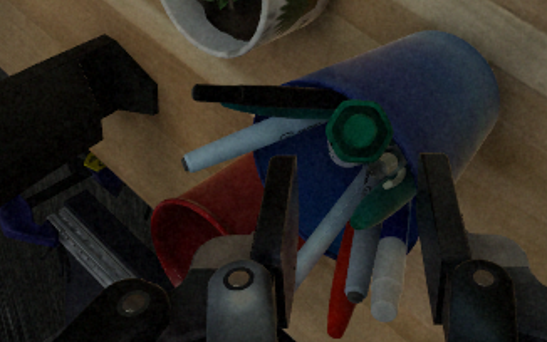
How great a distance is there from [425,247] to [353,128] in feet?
0.123

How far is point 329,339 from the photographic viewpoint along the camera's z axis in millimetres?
460

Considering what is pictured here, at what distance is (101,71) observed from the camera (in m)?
0.466

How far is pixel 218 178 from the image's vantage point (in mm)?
366

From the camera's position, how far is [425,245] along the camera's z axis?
144mm

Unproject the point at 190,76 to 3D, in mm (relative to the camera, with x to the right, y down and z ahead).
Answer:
(-57, -68, 422)

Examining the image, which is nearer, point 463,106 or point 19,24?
point 463,106

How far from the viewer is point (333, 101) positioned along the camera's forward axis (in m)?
0.209

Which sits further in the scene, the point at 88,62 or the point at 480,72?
the point at 88,62

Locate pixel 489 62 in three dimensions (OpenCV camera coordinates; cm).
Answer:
(10.0, -5.0, 26.1)

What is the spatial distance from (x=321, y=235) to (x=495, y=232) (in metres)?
0.122

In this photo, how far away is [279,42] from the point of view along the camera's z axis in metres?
0.347

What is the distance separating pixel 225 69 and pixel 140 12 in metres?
0.085

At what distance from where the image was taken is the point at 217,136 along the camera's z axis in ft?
1.425

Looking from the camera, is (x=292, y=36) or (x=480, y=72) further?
(x=292, y=36)

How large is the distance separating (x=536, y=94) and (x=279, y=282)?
18.1 cm

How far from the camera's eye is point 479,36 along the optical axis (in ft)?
0.846

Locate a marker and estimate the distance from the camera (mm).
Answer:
(395, 237), 214 mm
